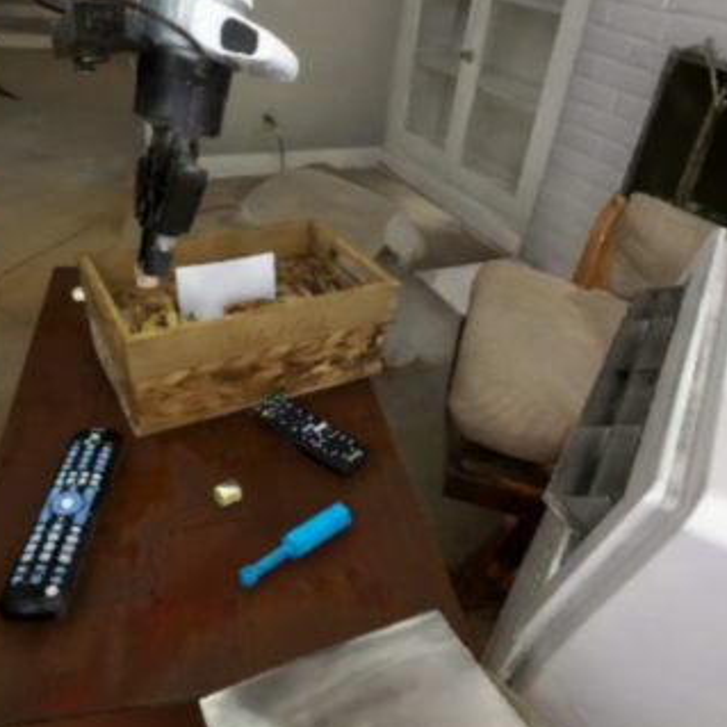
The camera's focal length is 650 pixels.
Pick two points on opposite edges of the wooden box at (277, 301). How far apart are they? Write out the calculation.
True span: about 32.6 cm
Endpoints: (95, 347), (389, 274)
Span in the image = sqrt((389 - 95)^2 + (347 - 274)^2) = 303 px
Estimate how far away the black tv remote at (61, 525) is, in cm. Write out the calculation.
True span: about 5.1 cm
Endpoints: (36, 514), (93, 539)
Span in the image = sqrt((93 - 36)^2 + (539 - 514)^2) = 62 px
Depth = focal length * true span / span in the image = 650 * 5.1 / 62 = 53.5 cm
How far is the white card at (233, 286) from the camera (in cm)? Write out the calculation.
True span: about 12.7 cm
Endpoints: (177, 296), (275, 280)
Span in the image = sqrt((275 - 177)^2 + (296 - 280)^2) = 99 px
Depth = focal length * true span / span in the image = 650 * 12.7 / 99 = 83.4 cm
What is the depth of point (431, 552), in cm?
56.8
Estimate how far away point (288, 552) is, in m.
0.54
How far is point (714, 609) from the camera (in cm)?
31.4
